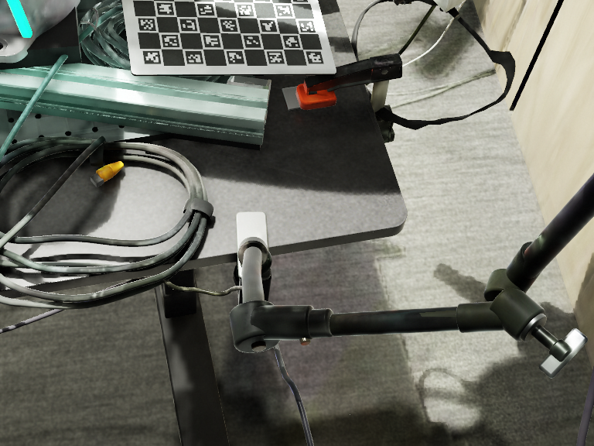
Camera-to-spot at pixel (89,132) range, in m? 0.91 metres
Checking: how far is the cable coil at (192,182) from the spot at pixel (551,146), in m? 1.04 metres
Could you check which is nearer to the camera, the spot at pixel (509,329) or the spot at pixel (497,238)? The spot at pixel (509,329)
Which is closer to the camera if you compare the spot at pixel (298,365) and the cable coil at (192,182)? The cable coil at (192,182)
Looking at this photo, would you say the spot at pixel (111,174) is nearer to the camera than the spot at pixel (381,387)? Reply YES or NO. YES
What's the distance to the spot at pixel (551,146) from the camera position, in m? 1.75 metres
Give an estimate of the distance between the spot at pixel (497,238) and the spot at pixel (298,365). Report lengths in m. 0.46 metres
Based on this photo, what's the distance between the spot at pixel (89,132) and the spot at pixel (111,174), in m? 0.05 metres
